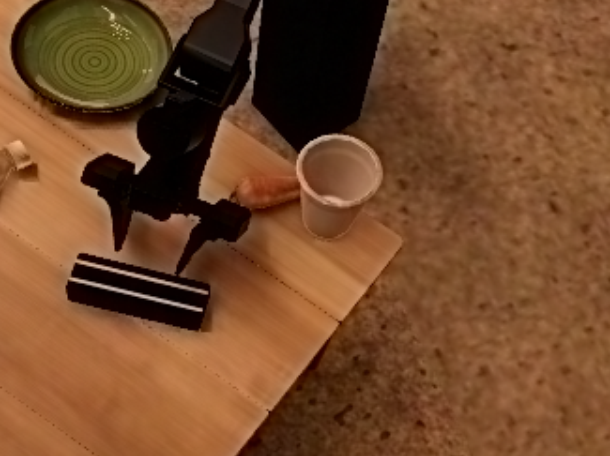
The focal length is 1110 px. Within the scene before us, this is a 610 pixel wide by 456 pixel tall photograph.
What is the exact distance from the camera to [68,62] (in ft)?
5.011

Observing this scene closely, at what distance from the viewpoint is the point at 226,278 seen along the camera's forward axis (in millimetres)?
1408

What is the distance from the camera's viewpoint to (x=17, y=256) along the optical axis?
1395 mm

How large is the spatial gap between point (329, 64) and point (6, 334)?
0.729 metres

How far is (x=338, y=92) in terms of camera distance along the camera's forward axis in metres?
1.939

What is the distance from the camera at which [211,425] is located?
1.315 meters

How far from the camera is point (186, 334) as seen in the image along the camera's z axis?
1367mm

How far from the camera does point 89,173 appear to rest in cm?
129.4

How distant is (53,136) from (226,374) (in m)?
0.391

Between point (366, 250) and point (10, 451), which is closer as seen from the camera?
point (10, 451)

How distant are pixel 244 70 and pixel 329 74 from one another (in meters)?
0.624

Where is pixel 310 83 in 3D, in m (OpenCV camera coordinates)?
(0.010, -0.238, 1.855)

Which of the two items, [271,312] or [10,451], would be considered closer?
[10,451]

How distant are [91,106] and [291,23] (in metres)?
0.432

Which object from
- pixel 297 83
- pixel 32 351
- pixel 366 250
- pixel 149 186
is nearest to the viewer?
pixel 149 186

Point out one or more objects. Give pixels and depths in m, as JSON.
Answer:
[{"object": "white translucent plastic cup", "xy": [344, 182], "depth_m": 1.447}, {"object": "orange toy carrot", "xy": [261, 196], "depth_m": 1.430}, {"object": "green round dish", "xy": [115, 42], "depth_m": 1.552}]

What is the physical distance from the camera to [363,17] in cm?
178.1

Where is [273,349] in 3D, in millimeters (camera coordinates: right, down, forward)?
(-38, 148, 1368)
